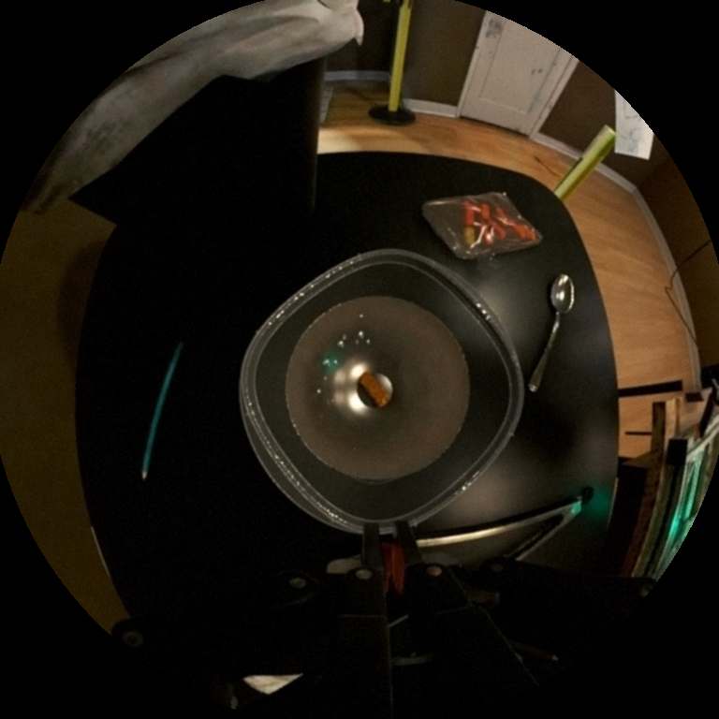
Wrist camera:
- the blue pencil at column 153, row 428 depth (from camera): 208 millimeters
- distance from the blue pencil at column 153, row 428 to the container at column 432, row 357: 292 millimeters
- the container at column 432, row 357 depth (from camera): 197 millimeters
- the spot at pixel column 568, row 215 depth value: 267 millimeters
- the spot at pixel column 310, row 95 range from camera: 98 millimeters
